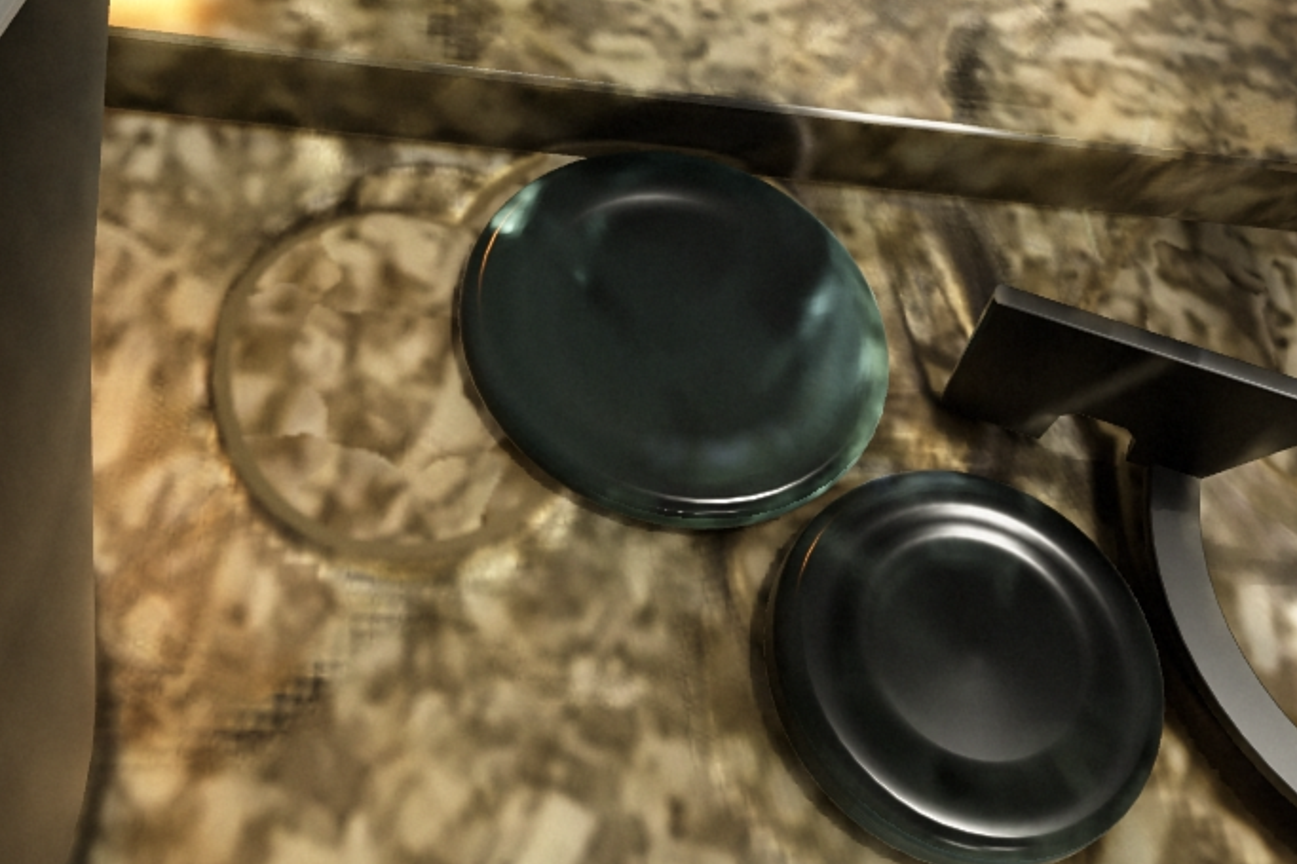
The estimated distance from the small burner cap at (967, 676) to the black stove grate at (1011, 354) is 6.4 centimetres.
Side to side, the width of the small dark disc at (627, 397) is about 8.8 centimetres.
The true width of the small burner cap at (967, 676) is 7.6 centimetres.
